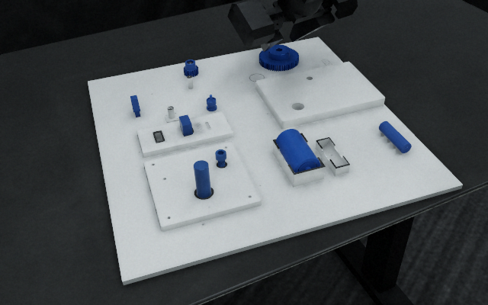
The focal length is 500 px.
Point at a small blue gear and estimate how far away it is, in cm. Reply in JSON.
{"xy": [192, 71], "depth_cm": 75.0}
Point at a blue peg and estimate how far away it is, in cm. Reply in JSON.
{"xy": [205, 181], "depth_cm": 53.1}
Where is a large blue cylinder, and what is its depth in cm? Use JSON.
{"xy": [289, 149], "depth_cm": 57.3}
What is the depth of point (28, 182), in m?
0.595
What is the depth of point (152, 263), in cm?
49.1
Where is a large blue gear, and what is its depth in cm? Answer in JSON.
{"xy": [284, 55], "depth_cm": 75.9}
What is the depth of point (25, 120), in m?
0.693
